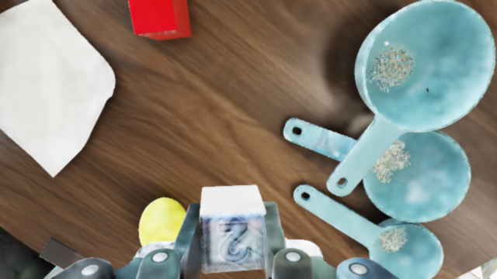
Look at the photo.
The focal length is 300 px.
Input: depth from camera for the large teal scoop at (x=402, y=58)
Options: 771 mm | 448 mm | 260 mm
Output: 260 mm
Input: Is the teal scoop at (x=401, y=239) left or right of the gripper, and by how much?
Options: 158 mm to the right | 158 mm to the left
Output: 158 mm to the right
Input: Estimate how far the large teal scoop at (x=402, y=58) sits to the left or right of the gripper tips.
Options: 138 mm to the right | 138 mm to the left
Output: 138 mm to the right
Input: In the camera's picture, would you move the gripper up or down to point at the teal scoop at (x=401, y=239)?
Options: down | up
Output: down
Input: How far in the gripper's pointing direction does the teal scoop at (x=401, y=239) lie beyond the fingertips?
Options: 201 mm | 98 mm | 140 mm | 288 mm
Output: 140 mm
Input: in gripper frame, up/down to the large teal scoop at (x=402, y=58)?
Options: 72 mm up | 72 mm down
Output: 72 mm up
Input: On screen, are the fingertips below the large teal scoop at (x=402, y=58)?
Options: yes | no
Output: yes
